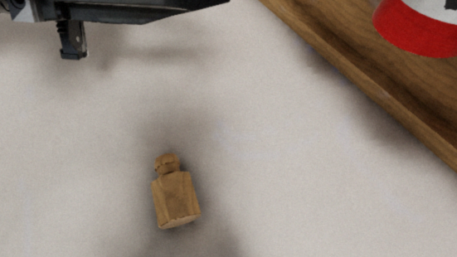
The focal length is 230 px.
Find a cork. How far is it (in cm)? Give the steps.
Pixel: (182, 194)
Edges: (163, 154), (180, 224)
Span in pixels = sqrt((180 - 163)^2 + (224 - 154)^2) = 72 px
True span: about 3.7 cm
Depth = focal length * true span / span in pixels = 230 * 3.7 / 72 = 11.8 cm
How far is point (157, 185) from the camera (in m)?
0.113
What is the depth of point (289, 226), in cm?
12.0
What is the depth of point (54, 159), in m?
0.140
